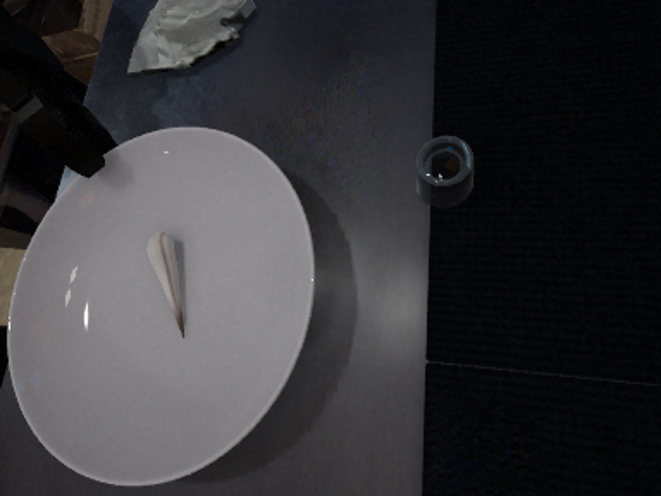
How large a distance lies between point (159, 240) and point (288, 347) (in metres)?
0.174

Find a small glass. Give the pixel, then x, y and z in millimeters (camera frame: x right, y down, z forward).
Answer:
(443,164), at (89, -66, 284)

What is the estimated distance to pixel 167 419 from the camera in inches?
12.61

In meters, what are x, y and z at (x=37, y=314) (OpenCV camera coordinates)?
(-0.293, 0.066, 0.369)

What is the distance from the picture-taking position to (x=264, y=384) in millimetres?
289

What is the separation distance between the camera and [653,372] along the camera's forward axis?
0.249 meters

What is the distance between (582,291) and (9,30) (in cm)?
53.9

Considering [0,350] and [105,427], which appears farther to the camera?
[0,350]

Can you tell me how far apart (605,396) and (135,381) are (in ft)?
1.288

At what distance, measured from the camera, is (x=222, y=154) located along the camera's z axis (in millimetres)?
356

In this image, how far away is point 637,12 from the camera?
12.38 inches

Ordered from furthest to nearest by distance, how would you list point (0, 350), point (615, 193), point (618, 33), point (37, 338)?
point (0, 350) > point (37, 338) > point (618, 33) > point (615, 193)

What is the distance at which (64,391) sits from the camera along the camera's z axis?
1.130 feet

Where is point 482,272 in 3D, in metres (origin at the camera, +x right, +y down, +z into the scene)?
(0.126, 0.021, 0.297)

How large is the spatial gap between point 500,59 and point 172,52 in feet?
1.178

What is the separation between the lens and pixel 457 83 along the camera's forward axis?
0.345 meters

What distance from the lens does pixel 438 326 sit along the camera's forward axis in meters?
0.296

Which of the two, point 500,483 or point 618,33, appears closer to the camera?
point 500,483
